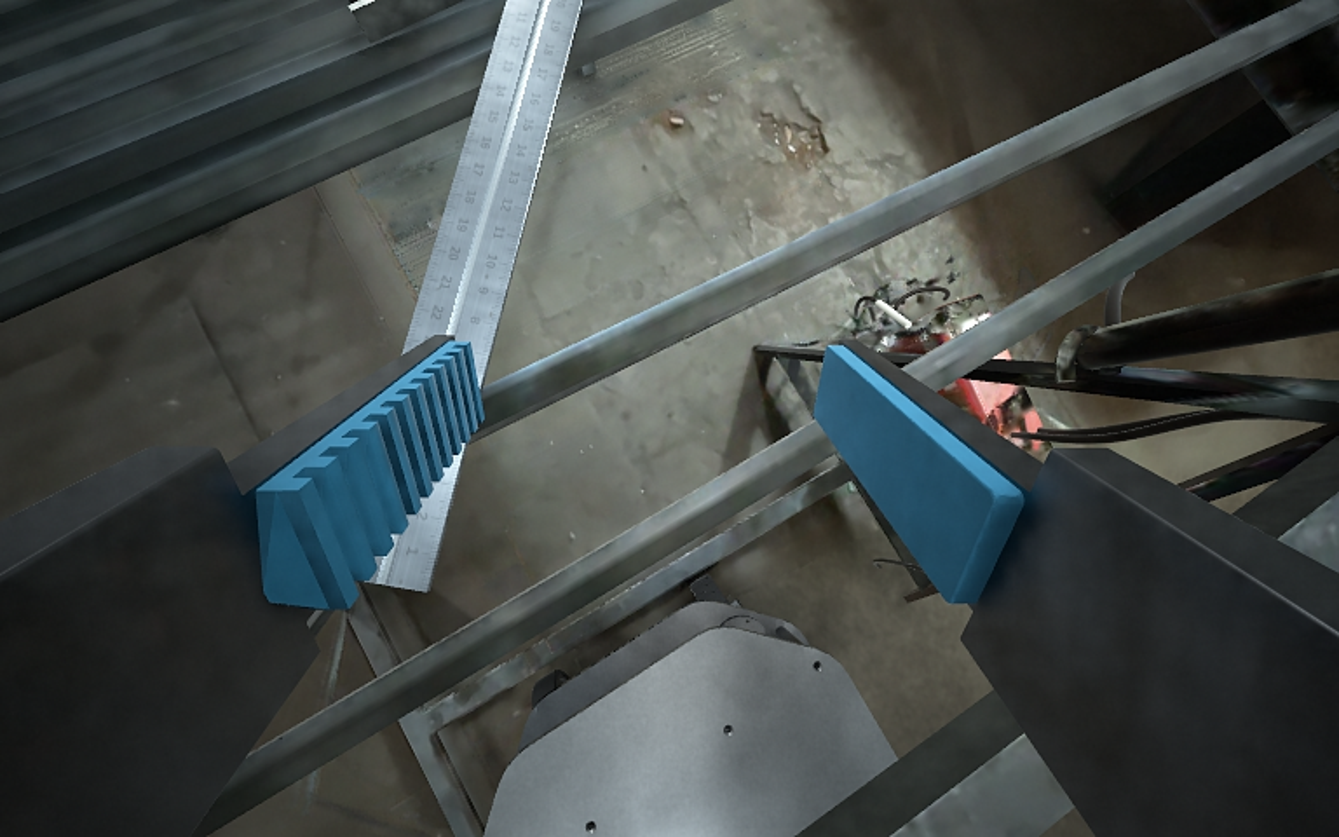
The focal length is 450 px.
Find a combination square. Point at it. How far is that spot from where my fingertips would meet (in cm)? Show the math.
Where the fingertips would meet: pixel (650, 379), depth ≈ 9.0 cm
Combination square: pixel (522, 103), depth ≈ 15.1 cm
Forward = object depth − fingertip depth = 15.1 − 9.0 = 6.1 cm
Right of the fingertips ≈ -4.6 cm
Down from the fingertips ≈ -9.8 cm
Straight-line distance = √(forward² + right² + down²) = √(6.1² + (-4.6)² + (-9.8)²) = 12.4 cm
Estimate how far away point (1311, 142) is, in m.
0.186
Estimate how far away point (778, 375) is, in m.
1.076
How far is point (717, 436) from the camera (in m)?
1.039
